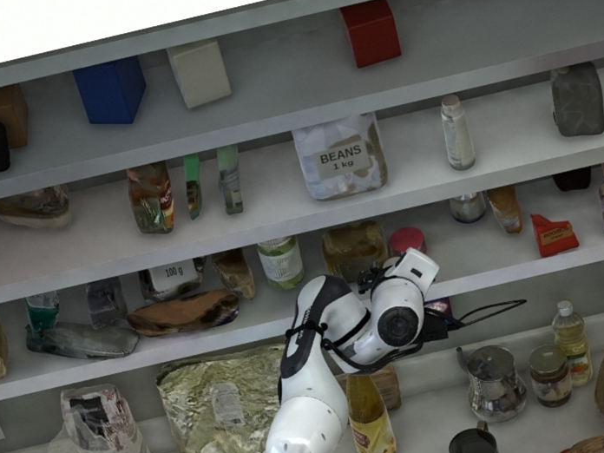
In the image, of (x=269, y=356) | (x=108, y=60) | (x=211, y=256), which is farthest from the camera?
(x=269, y=356)

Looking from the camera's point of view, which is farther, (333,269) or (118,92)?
(333,269)

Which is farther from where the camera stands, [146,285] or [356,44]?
[146,285]

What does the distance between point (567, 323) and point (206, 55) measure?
40.90 inches

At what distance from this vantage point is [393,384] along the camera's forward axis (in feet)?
16.188

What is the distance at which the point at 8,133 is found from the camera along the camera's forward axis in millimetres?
4268

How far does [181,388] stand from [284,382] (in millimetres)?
829

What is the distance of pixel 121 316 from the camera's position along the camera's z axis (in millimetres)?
4586

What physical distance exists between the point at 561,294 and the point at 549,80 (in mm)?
556

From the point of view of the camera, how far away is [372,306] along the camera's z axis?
13.844 ft

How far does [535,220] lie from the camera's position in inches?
176.98

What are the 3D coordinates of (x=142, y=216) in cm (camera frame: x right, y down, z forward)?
(-27.9, -1.7, 439.1)

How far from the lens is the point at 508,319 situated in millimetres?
4934

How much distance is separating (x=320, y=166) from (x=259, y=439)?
828 millimetres

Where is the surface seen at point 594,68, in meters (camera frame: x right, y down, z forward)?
(0.509, -0.274, 4.340)

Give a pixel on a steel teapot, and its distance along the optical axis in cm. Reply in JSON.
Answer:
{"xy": [491, 375], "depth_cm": 485.6}

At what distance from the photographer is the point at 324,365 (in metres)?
4.070

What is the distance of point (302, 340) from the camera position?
4.090m
